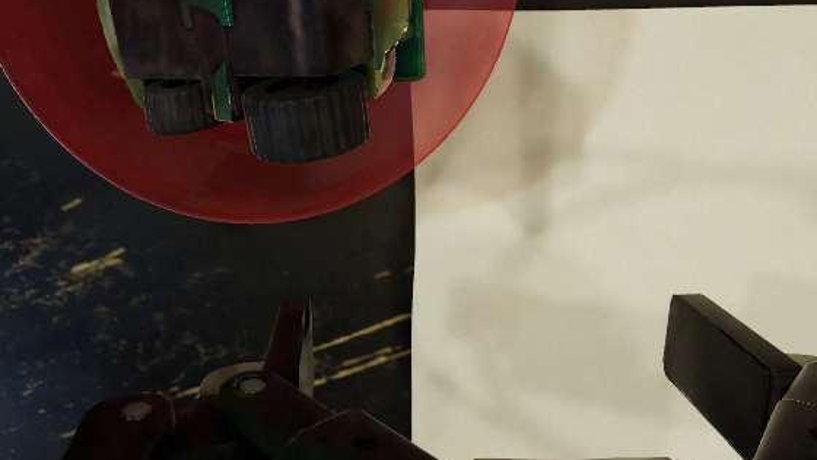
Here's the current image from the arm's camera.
Query: How much space is there between your fingertips and the spot at [15, 424] (centimeters)? Roughly is fine. Answer in JSON.
Result: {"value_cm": 17}
Query: Give me the side offset to the spot at [648, 352], measured from the fingertips. Give it in centimeters. Roughly is fine. Answer in JSON. Count right as positive.
Result: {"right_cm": 7}
Query: What's the remaining forward stroke to the spot at [648, 352] (centimeters)? Roughly is fine. Answer in JSON.
Result: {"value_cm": 4}
Query: Lateral shift needed to align the end effector with the spot at [579, 415] (centimeters)? Roughly is fine. Answer in JSON. Positive means right.
Result: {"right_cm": 5}
Query: how far in front of the tool tip is the spot at [579, 415], along the approach
Give it in centimeters. Roughly is fine. Answer in JSON.
Result: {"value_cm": 4}
Query: What is the up/down distance the TCP must travel in the tool frame to align with the spot at [648, 352] (centimeters)? Roughly is fine. Answer in JSON. Positive means down.
Result: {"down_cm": 3}
Query: Along the gripper frame's vertical axis, how far is the spot at [579, 415] from where the gripper points (centimeters)? Roughly is fine. Answer in JSON. Use signs: + is down.
Result: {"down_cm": 6}
